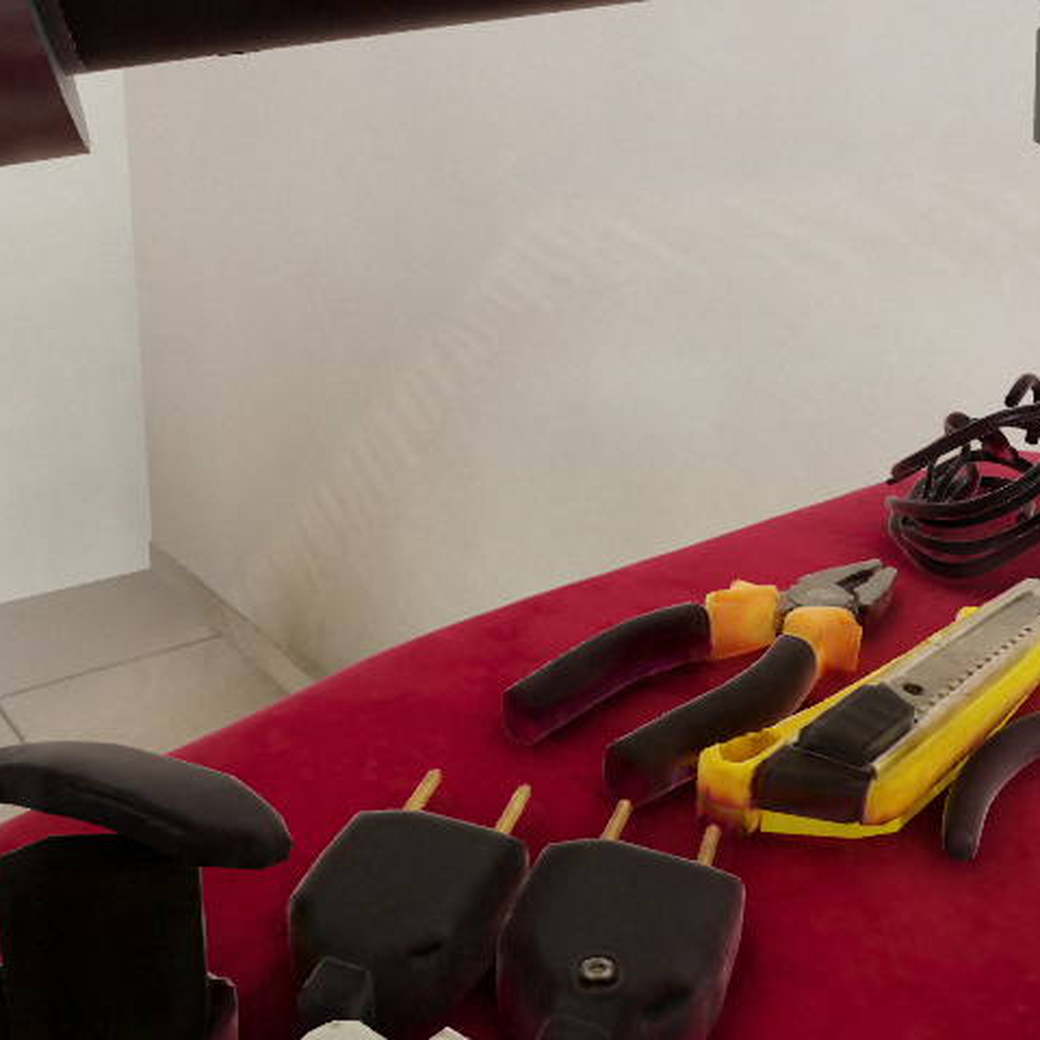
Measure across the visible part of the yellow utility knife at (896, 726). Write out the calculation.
Real size ~ 3.2 cm
Opposite edges: (868, 673), (935, 796)
Apparent size = sqrt((935 - 868)**2 + (796 - 673)**2) = 140 px
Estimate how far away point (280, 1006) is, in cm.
15.7
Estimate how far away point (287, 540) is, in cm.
167.7
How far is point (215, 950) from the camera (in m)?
0.167
